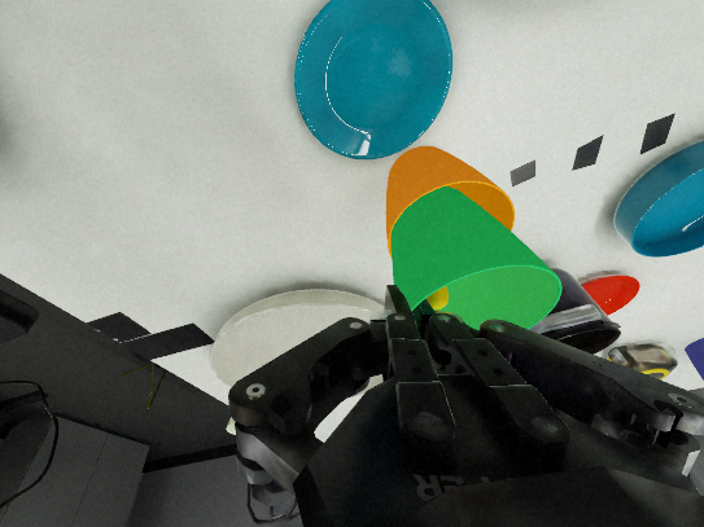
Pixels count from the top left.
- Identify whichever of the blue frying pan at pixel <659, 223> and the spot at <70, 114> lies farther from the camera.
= blue frying pan at pixel <659, 223>
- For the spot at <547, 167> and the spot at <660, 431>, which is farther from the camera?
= spot at <547, 167>
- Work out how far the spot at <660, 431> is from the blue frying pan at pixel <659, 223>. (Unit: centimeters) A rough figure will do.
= 33
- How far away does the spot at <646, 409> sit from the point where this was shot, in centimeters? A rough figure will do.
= 8
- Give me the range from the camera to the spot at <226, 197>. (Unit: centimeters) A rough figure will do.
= 25
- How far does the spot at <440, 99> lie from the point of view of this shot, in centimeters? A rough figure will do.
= 21
